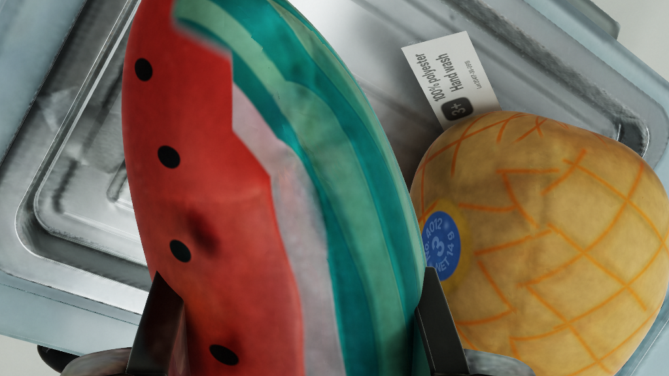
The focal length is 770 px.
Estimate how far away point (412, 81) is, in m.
0.27
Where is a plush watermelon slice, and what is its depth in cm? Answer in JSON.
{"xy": [283, 273], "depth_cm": 13.4}
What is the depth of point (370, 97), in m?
0.26
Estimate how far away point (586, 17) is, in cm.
27.6
